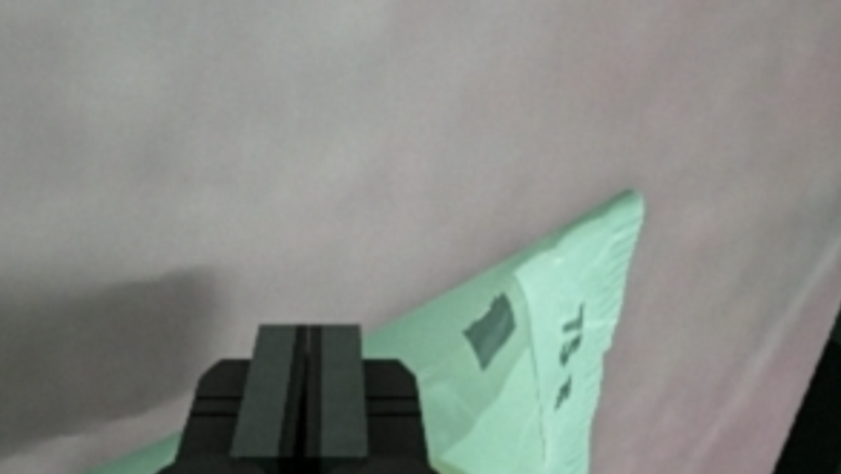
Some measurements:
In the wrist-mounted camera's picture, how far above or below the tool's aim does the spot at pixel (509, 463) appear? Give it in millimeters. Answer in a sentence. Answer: In the end effector frame, the vertical misalignment between the approach axis and the spot at pixel (509, 463) is 38 millimetres down.
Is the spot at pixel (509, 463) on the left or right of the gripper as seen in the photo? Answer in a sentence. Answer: Aligning the TCP with the spot at pixel (509, 463) requires a shift to the right.
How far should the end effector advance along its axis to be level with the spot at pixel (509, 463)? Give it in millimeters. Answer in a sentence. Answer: The fingertips would draw level with the spot at pixel (509, 463) after a forward move of 48 millimetres.
